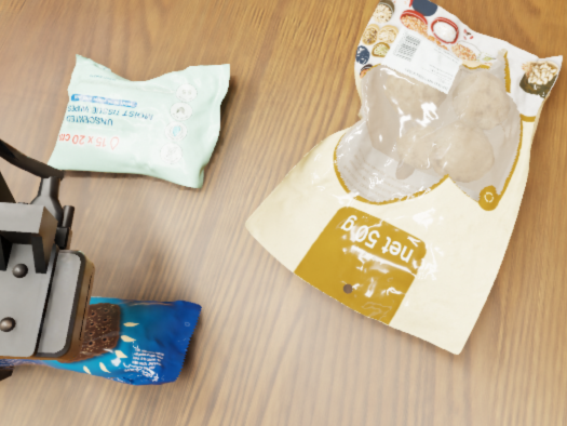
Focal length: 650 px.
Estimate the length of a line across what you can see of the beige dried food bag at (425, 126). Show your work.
Actual size: about 21.1 cm
Endpoints: (346, 305), (469, 28)
Apparent size = sqrt((469 - 346)^2 + (305 - 28)^2) = 303 px
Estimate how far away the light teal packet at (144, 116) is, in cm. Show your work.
Actual size: about 10.6 cm
Endpoints: (67, 106), (220, 127)
Apparent size = sqrt((220 - 67)^2 + (127 - 106)^2) = 154 px
Depth = focal length * actual size / apparent size = 650 * 10.6 / 154 = 44.7 cm
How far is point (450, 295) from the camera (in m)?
0.381
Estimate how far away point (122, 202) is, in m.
0.438
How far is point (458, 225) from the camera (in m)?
0.396
